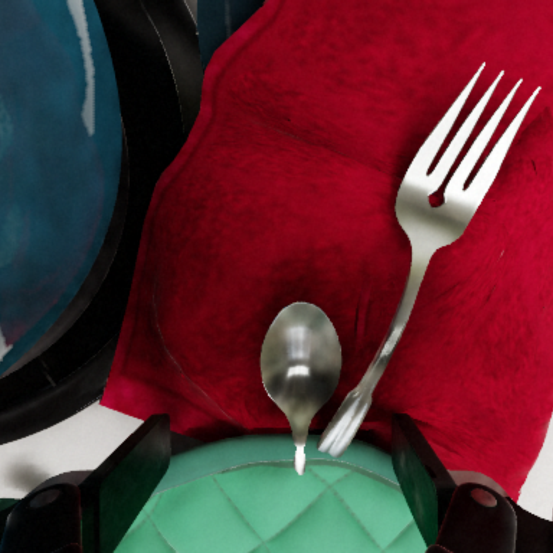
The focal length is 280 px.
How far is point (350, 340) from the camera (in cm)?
12.1
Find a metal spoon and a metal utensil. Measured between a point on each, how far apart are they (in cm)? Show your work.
Metal spoon: pixel (303, 342), depth ≈ 11.0 cm
Metal utensil: pixel (414, 209), depth ≈ 9.4 cm
Gap across the image ≈ 6.0 cm
Depth gap = 11.0 − 9.4 = 1.6 cm
Total distance = √(gap across the image² + depth gap²) = √(6.0² + 1.6²) = 6.2 cm
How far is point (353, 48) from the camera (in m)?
0.092
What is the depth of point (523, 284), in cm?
10.1
